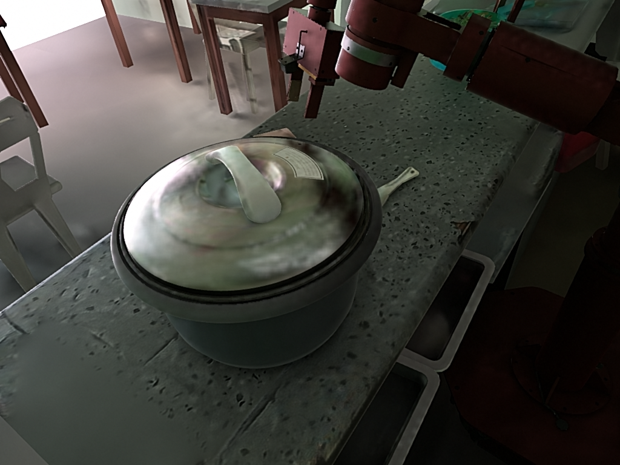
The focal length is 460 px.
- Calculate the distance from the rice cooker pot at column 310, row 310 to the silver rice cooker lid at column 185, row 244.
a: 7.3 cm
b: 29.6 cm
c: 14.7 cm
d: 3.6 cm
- c
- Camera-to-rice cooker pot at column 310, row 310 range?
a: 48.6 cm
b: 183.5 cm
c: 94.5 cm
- a
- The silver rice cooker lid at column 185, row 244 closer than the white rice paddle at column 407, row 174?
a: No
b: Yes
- b
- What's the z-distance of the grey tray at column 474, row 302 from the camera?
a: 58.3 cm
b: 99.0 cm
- b
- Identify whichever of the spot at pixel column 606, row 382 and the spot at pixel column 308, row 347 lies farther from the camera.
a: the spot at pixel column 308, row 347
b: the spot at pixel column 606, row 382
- b
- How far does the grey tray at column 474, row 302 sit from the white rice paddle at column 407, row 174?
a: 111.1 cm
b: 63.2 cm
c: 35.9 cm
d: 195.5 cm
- c
